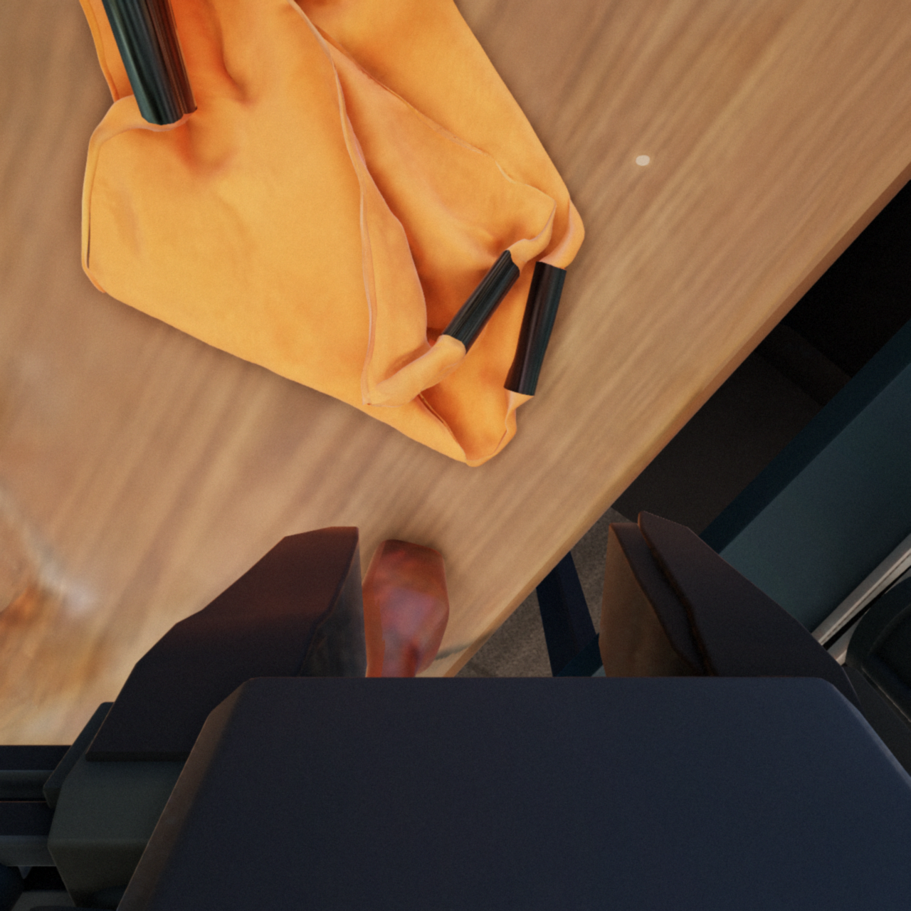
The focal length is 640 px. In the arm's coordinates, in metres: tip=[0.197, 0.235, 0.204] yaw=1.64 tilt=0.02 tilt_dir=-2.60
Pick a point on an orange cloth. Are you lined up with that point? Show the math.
Orange cloth: at (398, 216)
Going straight down, the gripper lands at: (470, 359)
Offset right in the picture ≈ -0.024 m
Offset up in the picture ≈ 0.052 m
Picture right, in the arm's axes = (cos(yaw), sin(yaw)) = (cos(1.64), sin(1.64)) = (-0.069, 0.998)
Picture up, in the arm's axes = (-sin(yaw), cos(yaw)) = (-0.998, -0.069)
Move = offset right * picture right + offset up * picture up = -0.024 * (-0.069, 0.998) + 0.052 * (-0.998, -0.069) = (-0.050, -0.028) m
Goal = tip + move = (0.197, 0.235) + (-0.050, -0.028) = (0.147, 0.207) m
Distance to move = sqrt((-0.050)^2 + (-0.028)^2) = 0.057 m
Lined up (within 0.02 m)? 0.057 >= 0.02, so no
